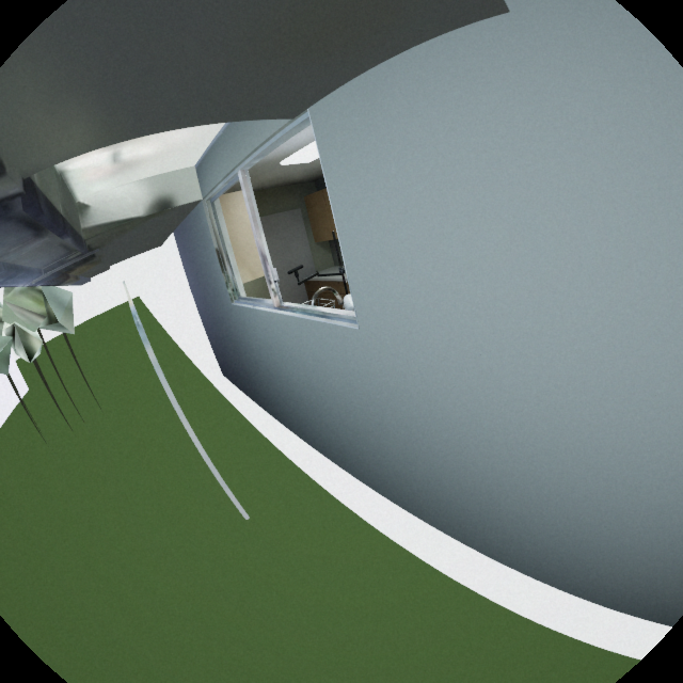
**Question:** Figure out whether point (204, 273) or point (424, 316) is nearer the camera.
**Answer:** point (424, 316)

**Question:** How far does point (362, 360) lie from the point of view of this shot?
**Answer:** about 135 cm

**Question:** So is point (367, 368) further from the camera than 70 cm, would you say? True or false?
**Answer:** true

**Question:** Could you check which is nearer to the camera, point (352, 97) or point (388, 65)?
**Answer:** point (388, 65)

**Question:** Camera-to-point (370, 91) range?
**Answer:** about 70 cm

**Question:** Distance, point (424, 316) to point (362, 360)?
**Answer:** about 45 cm

